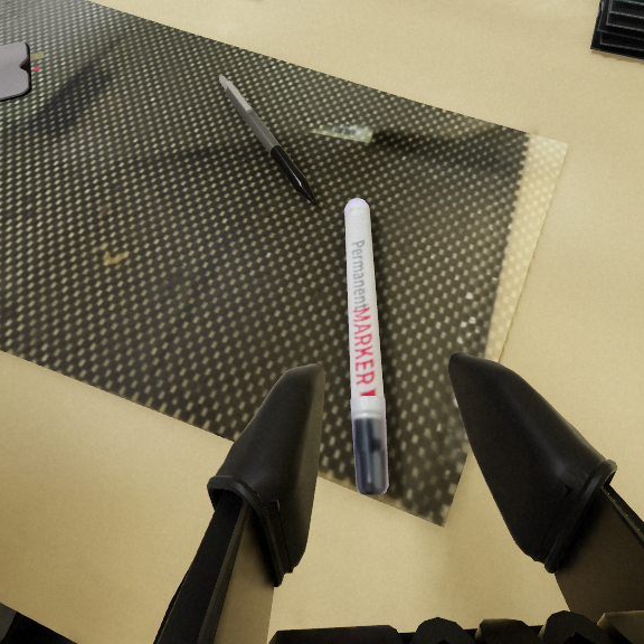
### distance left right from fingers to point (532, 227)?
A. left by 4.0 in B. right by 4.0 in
B

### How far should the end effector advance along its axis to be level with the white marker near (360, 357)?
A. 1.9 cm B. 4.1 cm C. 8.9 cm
B

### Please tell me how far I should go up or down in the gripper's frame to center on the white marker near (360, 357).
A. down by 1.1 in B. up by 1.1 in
A

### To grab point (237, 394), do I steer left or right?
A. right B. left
B

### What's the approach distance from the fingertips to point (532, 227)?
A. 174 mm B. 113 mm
B

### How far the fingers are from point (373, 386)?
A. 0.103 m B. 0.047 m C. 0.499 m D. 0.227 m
B

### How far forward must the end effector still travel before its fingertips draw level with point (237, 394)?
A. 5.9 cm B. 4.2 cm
B

